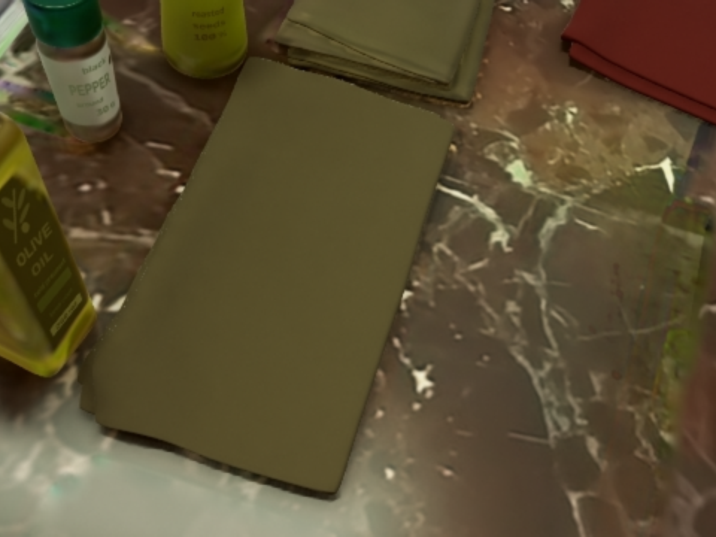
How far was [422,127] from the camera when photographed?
46.3 centimetres

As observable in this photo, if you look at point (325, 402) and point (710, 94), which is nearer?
point (325, 402)

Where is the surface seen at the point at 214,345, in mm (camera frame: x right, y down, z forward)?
(-72, 38, 376)

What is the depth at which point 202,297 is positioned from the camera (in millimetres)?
389

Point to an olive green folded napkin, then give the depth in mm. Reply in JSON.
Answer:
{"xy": [299, 257], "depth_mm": 407}

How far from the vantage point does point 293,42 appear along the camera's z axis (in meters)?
0.488

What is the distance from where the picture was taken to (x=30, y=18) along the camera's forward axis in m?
0.367

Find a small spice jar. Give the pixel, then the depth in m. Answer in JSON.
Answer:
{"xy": [64, 69], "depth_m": 0.388}

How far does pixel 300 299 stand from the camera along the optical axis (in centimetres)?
39.3

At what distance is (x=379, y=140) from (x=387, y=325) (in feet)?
0.408

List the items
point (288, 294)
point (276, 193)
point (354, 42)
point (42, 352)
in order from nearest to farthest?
point (42, 352) → point (288, 294) → point (276, 193) → point (354, 42)

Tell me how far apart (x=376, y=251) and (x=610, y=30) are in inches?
10.16

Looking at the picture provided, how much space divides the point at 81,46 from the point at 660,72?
373 mm

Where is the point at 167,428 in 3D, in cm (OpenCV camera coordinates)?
(-8.8, 7.4, 34.7)

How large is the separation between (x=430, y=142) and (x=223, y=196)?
0.428ft

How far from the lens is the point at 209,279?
395mm

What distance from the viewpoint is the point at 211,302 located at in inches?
15.30

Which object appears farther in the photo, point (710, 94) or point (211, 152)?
point (710, 94)

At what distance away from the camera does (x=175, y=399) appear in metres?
0.355
